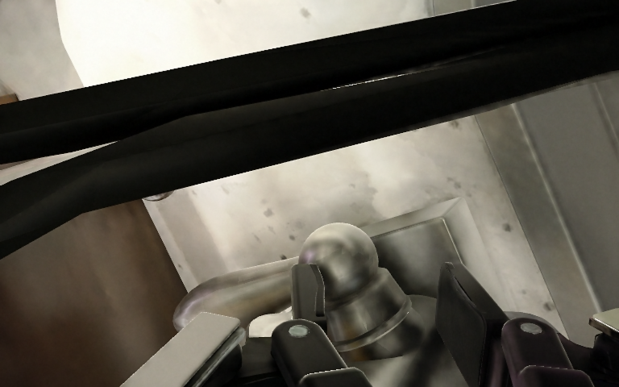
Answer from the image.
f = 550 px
Is the surface at (92,380) located on the left relative to the gripper in this image? True or false? Answer: True.
How should the jaws travel relative to themselves to get to the surface at (36,372)? A rough figure will do. Answer: Left: 5 in, down: 2 in and forward: 2 in.
How far are the gripper fingertips from the surface at (124,335)? A rough figure will do. Answer: 6 in.
Looking through the gripper camera, what's the vertical distance between the gripper's aim line and the surface at (92,380)? A rough figure will do. Answer: Down: 3 in.
